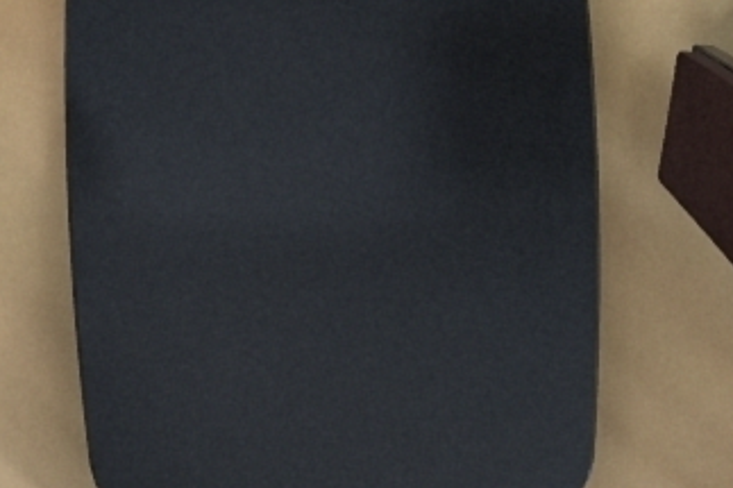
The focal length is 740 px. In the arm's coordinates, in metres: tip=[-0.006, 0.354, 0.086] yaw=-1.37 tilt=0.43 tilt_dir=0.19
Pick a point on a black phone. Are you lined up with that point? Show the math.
Black phone: at (323, 316)
Where the gripper would land: (326, 125)
Gap right in the image ≈ -0.001 m
Gap up in the image ≈ -0.029 m
Image right, in the arm's axes = (cos(yaw), sin(yaw)) = (cos(-1.37), sin(-1.37)) = (0.199, -0.980)
Image up, in the arm's axes = (-sin(yaw), cos(yaw)) = (0.980, 0.199)
Move = gap right × image right + gap up × image up = -0.001 × (0.199, -0.980) + (-0.029) × (0.980, 0.199) = (-0.029, -0.005) m
Target = tip + move = (-0.006, 0.354) + (-0.029, -0.005) = (-0.035, 0.349) m
Length of the move = √((-0.029)² + (-0.005)²) = 0.029 m
Lined up (within 0.02 m)? 0.029 ≥ 0.02, so no
